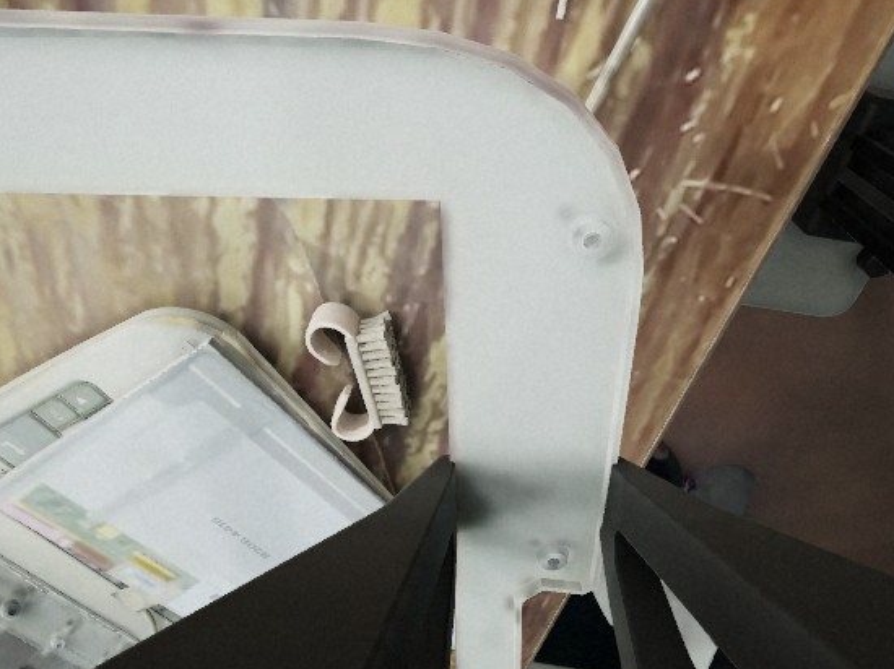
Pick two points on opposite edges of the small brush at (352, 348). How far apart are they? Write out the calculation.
True size ≈ 5.6 cm
Edges: (341, 303), (374, 428)
Size in the image = √((374 − 341)² + (428 − 303)²) = 129 px
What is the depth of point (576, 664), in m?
1.319
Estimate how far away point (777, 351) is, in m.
1.183
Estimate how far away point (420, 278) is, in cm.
24.7
